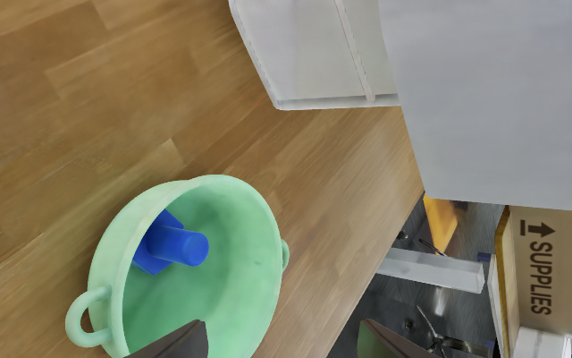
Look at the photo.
Which one's nearer, the surface at column 393, row 223 or the surface at column 512, row 281? Return JSON.
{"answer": "surface at column 393, row 223"}
Which of the surface at column 511, row 321 and the surface at column 136, row 180 is at the greater distance from the camera? Return JSON.
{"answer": "surface at column 511, row 321"}
Who is nearer to the camera, the surface at column 305, row 149 or the surface at column 371, row 39? Return JSON.
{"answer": "surface at column 371, row 39"}
how far the surface at column 305, row 149 from the surface at column 315, row 142
Give it in inches. Return JSON.
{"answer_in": 0.9}
Find the distance between the surface at column 315, row 142 and the camera. Give it in inches. Return JSON.
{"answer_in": 20.0}
